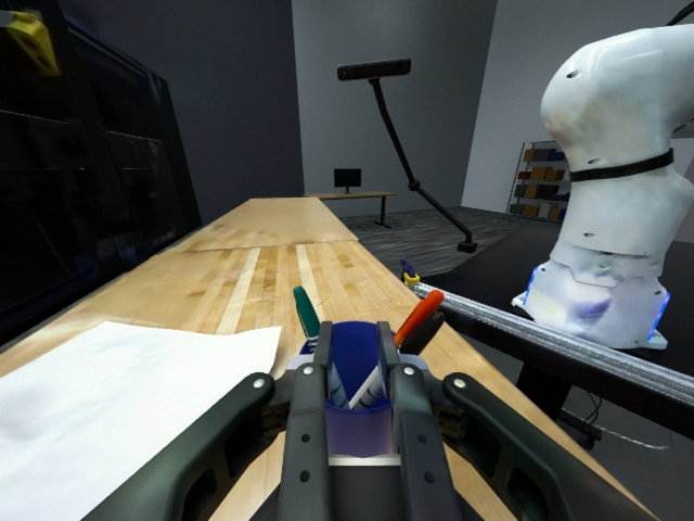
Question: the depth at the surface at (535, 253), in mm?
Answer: The depth is 769mm.

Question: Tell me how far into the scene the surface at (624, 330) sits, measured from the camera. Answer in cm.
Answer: 32.3cm, roughly.

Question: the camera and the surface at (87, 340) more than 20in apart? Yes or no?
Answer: no

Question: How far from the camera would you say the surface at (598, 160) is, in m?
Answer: It's roughly 0.291m from the lens.

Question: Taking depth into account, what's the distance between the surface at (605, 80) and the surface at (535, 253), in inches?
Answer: Somewhere around 25.8in.

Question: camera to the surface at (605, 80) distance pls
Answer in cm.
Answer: I'd estimate 24.5cm.

